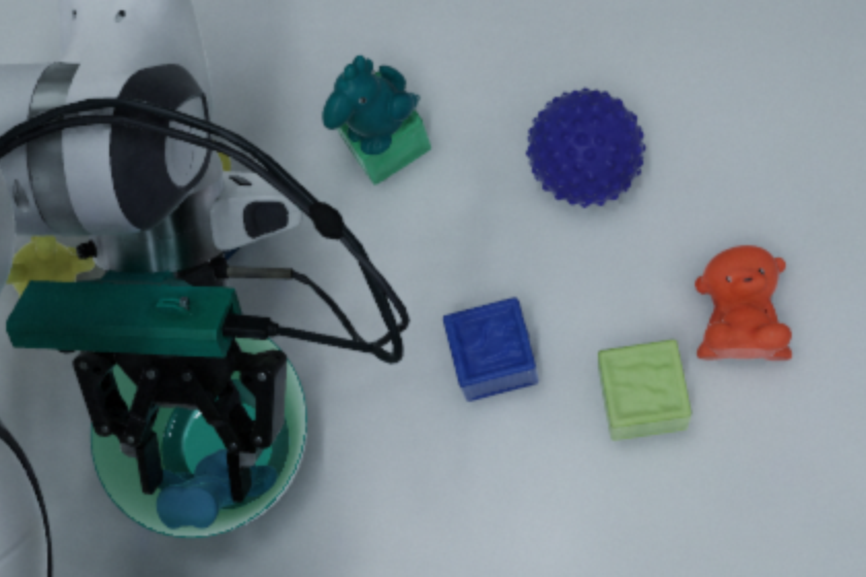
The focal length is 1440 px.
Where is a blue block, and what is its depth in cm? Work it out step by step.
Position in the image: (487, 343)
Opposite edges: (453, 359), (529, 339)
Size in pixels = sqrt((529 - 453)^2 + (359 - 339)^2) = 79 px
Actual size ≈ 5.4 cm
Distance = focal length * actual size / size in pixels = 1440 * 5.4 / 79 = 98.4 cm
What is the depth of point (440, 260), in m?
1.08
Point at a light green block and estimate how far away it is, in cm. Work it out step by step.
Position in the image: (654, 402)
Opposite edges: (637, 344), (652, 434)
Size in pixels = sqrt((652 - 637)^2 + (434 - 344)^2) = 91 px
Actual size ≈ 6.6 cm
Distance = focal length * actual size / size in pixels = 1440 * 6.6 / 91 = 104.4 cm
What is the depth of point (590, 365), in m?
1.04
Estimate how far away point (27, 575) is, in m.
0.41
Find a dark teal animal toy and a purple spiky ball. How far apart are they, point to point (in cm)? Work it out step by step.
Dark teal animal toy: at (370, 112), depth ≈ 103.1 cm
Purple spiky ball: at (578, 165), depth ≈ 101.5 cm
Gap in the image plane ≈ 15.2 cm
Depth gap = 103.1 - 101.5 = 1.6 cm
Total distance = sqrt(gap in the image plane^2 + depth gap^2) = sqrt(15.2^2 + 1.6^2) = 15.3 cm
